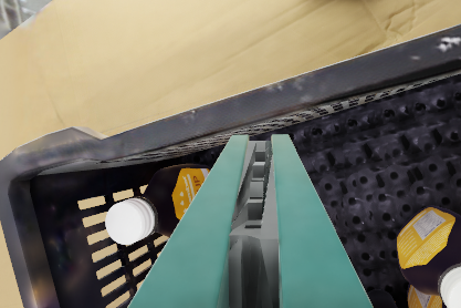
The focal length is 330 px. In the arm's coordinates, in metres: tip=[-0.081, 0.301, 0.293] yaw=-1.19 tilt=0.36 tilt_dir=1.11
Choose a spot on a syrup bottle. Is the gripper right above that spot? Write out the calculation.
Syrup bottle: pixel (431, 227)
Going straight down, the gripper lands at: (330, 144)
Offset right in the picture: about 0.098 m
Offset up in the picture: about -0.077 m
Picture right, in the arm's axes = (cos(yaw), sin(yaw)) = (cos(-1.19), sin(-1.19)) = (0.372, -0.928)
Picture up, in the arm's axes = (-sin(yaw), cos(yaw)) = (0.928, 0.372)
Move = offset right * picture right + offset up * picture up = 0.098 * (0.372, -0.928) + (-0.077) * (0.928, 0.372) = (-0.035, -0.120) m
Target = tip + move = (-0.081, 0.301) + (-0.035, -0.120) = (-0.116, 0.181) m
Distance to move = sqrt((-0.035)^2 + (-0.120)^2) = 0.125 m
Lined up (within 0.02 m)? 0.125 >= 0.02, so no
